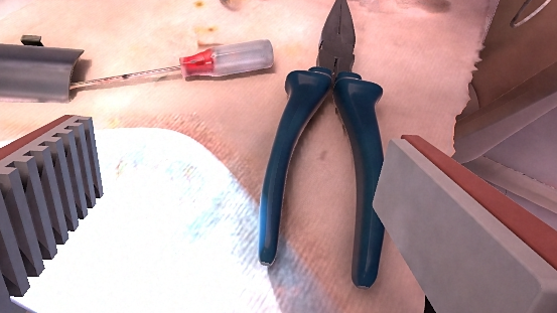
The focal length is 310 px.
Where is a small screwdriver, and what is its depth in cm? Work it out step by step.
Pixel: (226, 65)
Edge pixels: (70, 85), (272, 52)
Span in the image = sqrt((272 - 70)^2 + (85 - 52)^2) = 205 px
Physical span ≈ 12.0 cm
Distance from the camera = focal length * physical span / span in the image = 310 * 12.0 / 205 = 18.1 cm
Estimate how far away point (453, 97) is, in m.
0.19
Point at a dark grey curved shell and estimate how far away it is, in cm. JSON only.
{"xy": [45, 70], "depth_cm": 18.0}
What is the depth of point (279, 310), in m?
0.12
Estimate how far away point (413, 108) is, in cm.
18.5
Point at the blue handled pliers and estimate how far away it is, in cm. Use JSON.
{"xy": [349, 96], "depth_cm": 16.4}
